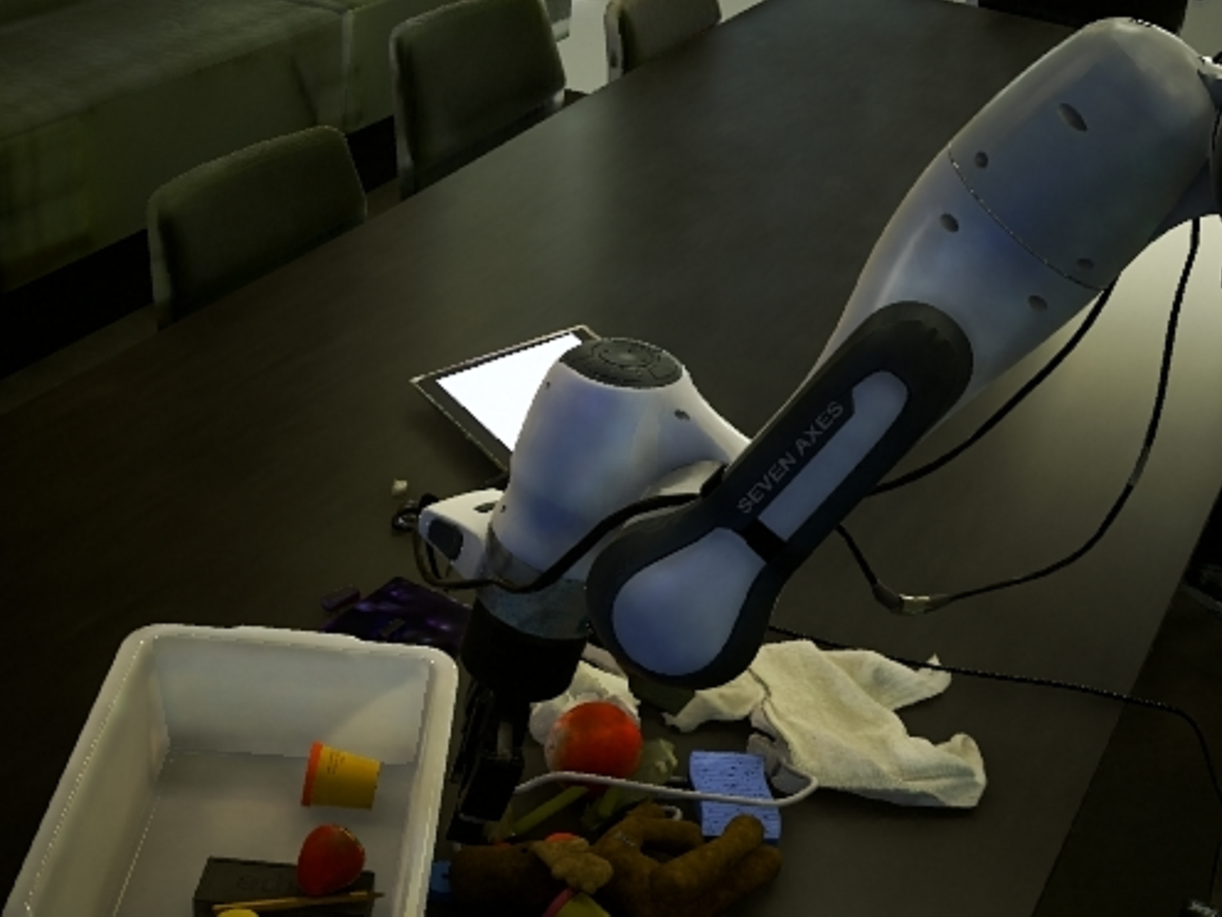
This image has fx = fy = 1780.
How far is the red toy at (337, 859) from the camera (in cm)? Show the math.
Physical span ≈ 4.7 cm
Opposite edges: (298, 859), (364, 859)
Apparent span = 364 − 298 = 66 px
Depth = focal length × physical span / apparent span = 1780 × 4.7 / 66 = 126.8 cm
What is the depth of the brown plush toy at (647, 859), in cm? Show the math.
Physical span ≈ 25.2 cm
Opposite edges: (450, 859), (780, 859)
Apparent span = 780 − 450 = 330 px
Depth = focal length × physical span / apparent span = 1780 × 25.2 / 330 = 135.9 cm
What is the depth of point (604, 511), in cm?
102.5
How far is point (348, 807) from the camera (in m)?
1.397
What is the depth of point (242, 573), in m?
1.706
